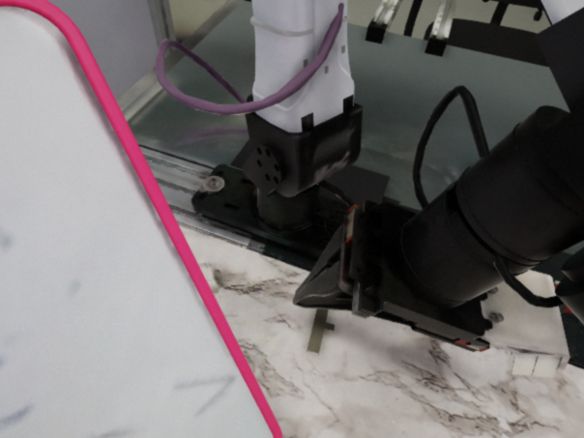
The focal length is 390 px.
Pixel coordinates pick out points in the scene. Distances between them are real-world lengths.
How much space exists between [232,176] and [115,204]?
10.38 inches

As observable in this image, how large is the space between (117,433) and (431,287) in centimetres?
18.2

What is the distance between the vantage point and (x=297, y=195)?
355 millimetres

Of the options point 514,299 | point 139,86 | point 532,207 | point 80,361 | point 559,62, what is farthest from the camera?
point 139,86

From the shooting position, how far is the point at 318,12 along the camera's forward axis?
233 mm

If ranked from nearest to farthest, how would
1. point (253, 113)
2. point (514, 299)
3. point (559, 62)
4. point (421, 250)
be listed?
point (559, 62)
point (421, 250)
point (514, 299)
point (253, 113)

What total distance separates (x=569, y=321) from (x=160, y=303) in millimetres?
377

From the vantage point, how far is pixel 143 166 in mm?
187

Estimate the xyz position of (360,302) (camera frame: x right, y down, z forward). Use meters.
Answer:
(0.037, 0.045, 0.215)

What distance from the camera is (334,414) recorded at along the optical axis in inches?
12.37

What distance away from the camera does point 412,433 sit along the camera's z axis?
1.013 feet

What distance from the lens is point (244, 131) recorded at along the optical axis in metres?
0.52

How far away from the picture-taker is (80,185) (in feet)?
0.57

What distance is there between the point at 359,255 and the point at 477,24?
151.3 cm

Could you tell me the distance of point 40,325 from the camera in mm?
174

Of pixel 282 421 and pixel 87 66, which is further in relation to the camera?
pixel 282 421

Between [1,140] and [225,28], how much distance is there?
0.62 metres

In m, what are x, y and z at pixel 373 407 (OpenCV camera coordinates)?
(0.066, 0.153, 0.319)

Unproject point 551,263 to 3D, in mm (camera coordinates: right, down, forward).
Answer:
(273, 47, 415)

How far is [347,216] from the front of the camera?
0.866ft

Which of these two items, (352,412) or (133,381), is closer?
(133,381)

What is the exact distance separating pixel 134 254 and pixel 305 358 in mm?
201

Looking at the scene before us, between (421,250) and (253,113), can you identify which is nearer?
(421,250)
